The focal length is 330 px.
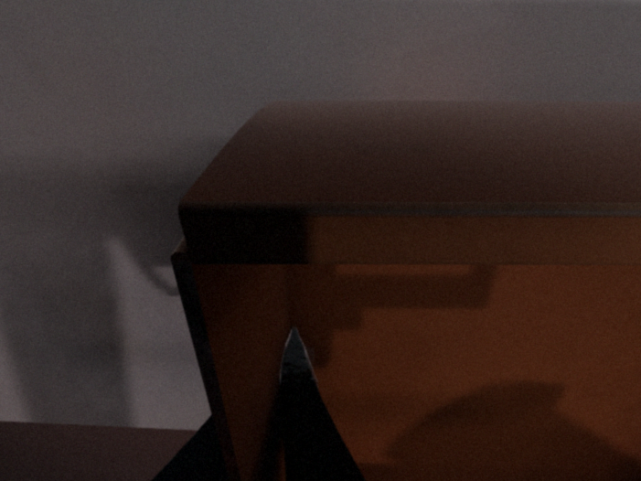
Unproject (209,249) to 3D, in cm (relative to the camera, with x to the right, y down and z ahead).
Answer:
(-0.8, 0.1, 2.5)

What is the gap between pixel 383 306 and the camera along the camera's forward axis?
10.6 cm

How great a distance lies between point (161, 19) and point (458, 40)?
99mm

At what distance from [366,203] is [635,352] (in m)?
0.152

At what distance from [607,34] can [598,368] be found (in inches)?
4.62

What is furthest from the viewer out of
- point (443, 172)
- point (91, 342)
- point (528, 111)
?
point (91, 342)

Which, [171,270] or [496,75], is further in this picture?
[171,270]

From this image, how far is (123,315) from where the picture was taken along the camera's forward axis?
0.181 metres

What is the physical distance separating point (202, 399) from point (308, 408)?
17.5 cm

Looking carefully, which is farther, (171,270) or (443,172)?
(171,270)

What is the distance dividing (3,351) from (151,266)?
12.4 cm

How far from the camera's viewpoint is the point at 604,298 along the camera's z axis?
10.5cm

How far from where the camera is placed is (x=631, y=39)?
0.109 meters

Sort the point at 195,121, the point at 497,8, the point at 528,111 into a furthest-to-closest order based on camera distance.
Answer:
the point at 195,121
the point at 497,8
the point at 528,111

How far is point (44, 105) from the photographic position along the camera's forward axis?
4.90 inches

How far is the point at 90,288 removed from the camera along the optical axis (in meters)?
0.171

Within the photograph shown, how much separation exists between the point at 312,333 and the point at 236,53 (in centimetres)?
10.0

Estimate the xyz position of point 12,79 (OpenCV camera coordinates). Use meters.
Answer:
(-0.111, -0.058, 0.120)

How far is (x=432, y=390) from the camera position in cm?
12.9

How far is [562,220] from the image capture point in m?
0.024

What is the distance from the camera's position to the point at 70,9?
0.356 ft

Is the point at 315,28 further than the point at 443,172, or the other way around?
the point at 315,28

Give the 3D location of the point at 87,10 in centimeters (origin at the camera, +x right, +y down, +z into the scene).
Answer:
(-7.6, -7.5, 10.9)
